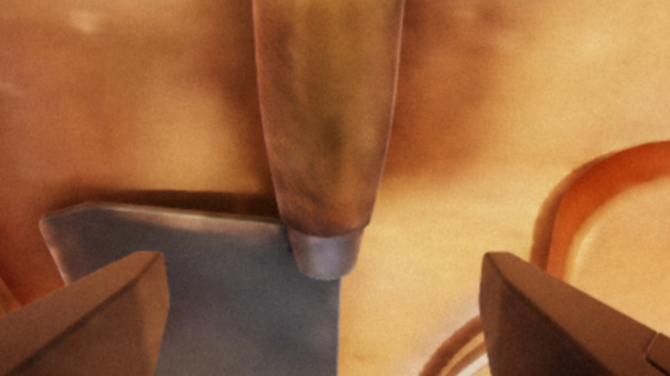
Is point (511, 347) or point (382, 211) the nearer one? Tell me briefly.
Closer: point (511, 347)
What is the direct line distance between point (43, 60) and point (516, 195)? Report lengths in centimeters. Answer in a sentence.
The distance is about 11.6 centimeters.
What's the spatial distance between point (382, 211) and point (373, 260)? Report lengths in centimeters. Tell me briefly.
roughly 1.8 centimeters
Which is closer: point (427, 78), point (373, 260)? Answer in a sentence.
Point (427, 78) is nearer.
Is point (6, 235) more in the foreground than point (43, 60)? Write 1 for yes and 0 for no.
0
